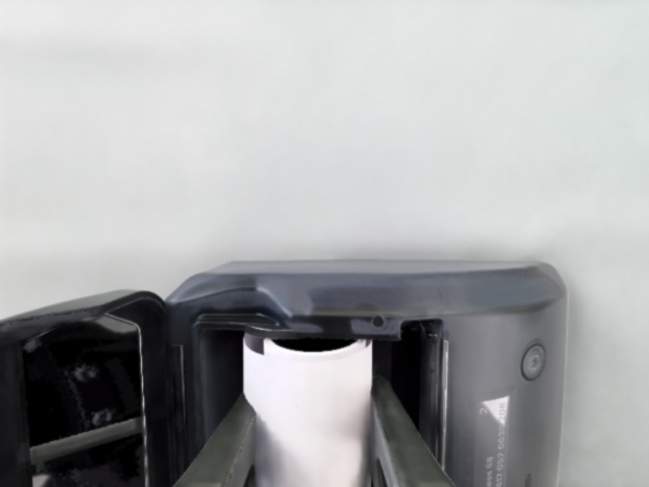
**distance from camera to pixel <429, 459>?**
It's roughly 6.3 cm from the lens.

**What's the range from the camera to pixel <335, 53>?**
The camera is 12.7 cm from pixel <335, 53>.

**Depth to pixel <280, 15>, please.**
Estimated at 12.8 cm.

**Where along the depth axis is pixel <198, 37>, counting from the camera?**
Looks like 13.1 cm.

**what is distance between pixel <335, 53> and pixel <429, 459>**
It comes to 13.0 cm.

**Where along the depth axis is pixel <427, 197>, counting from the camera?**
The camera is 12.8 cm from pixel <427, 197>.

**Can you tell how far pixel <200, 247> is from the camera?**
The depth is 13.8 cm.

